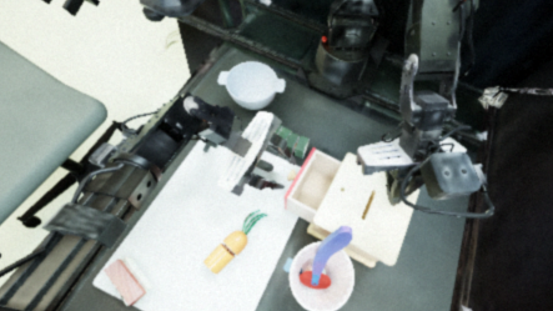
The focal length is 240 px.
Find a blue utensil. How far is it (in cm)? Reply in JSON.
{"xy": [317, 279], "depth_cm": 42.1}
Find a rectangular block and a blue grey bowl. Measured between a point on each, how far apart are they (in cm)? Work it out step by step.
Rectangular block: at (120, 270), depth ~ 40.1 cm
Blue grey bowl: at (255, 84), depth ~ 62.8 cm
Offset in the image plane ~ 42.4 cm
Depth offset = 62.8 - 40.1 = 22.7 cm
Total distance = sqrt(offset in the image plane**2 + depth offset**2) = sqrt(42.4**2 + 22.7**2) = 48.1 cm
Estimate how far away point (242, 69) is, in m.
0.596
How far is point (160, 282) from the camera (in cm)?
43.1
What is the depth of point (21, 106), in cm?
71.2
